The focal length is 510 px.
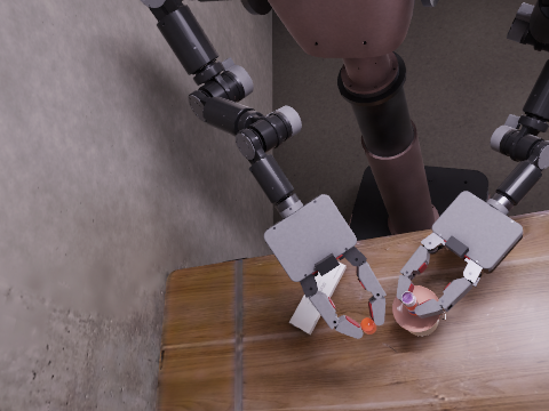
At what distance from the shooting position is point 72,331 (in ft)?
3.497

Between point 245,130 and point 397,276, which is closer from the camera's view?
point 245,130

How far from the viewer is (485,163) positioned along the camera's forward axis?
7.167 ft

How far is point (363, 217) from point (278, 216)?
546mm

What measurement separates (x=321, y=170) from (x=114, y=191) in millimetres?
1347

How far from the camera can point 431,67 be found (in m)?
2.507

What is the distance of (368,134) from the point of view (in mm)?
1330

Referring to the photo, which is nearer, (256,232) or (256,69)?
(256,232)

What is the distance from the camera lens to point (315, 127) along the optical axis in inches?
102.33

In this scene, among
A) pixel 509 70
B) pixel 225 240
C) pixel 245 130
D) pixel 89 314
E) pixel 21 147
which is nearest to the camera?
pixel 245 130

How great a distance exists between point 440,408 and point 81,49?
117.7 cm

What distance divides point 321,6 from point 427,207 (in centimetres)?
97.6

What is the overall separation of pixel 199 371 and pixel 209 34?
1375 mm

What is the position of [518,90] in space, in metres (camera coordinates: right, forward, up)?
(1.109, 2.283, 0.522)

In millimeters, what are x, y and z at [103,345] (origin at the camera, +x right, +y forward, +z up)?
(-387, 1149, -317)

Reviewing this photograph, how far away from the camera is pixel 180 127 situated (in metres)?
1.686

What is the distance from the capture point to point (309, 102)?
2.687 m

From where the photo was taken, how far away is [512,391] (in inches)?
40.29

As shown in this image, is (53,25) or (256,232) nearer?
(53,25)

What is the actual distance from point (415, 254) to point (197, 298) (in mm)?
623

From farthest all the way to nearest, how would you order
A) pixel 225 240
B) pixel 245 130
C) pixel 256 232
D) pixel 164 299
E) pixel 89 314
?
1. pixel 256 232
2. pixel 225 240
3. pixel 164 299
4. pixel 89 314
5. pixel 245 130

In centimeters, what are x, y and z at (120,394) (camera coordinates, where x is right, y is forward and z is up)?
(-35.6, 117.5, -43.9)

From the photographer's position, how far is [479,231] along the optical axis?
1.012 metres
